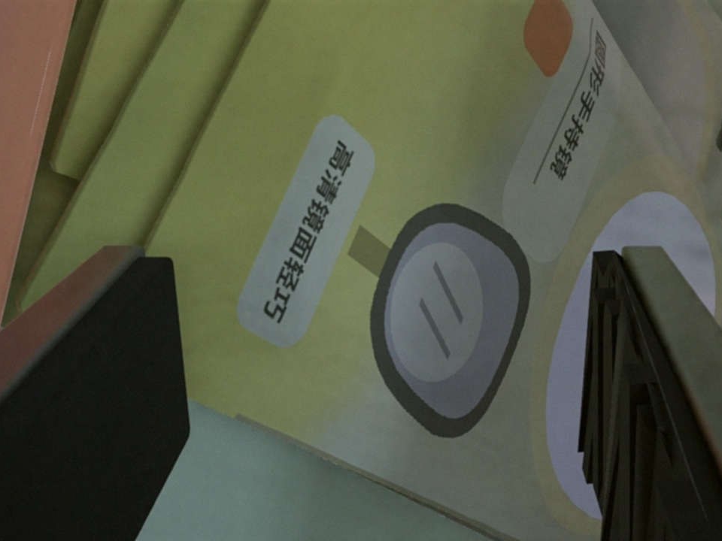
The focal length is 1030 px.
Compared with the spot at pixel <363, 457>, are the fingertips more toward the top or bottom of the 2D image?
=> The fingertips are closer to the top edge than the spot at pixel <363, 457>.
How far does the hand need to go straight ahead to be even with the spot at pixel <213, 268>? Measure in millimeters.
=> That'd be 40mm.
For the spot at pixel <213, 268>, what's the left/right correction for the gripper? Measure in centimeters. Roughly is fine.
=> Roughly 3cm to the left for the spot at pixel <213, 268>.
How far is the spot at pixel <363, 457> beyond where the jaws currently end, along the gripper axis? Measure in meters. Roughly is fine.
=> 0.06m or so.
